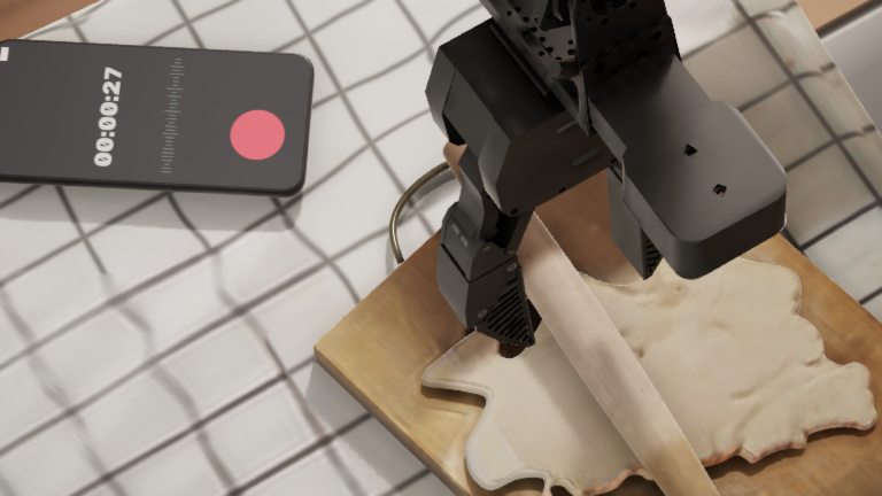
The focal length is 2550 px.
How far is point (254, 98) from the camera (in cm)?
124.8
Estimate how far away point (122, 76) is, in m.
1.252
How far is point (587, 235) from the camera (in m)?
1.218
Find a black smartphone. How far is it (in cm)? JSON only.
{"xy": [103, 131], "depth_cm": 124.2}
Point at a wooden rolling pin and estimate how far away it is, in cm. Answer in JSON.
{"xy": [678, 462], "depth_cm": 114.7}
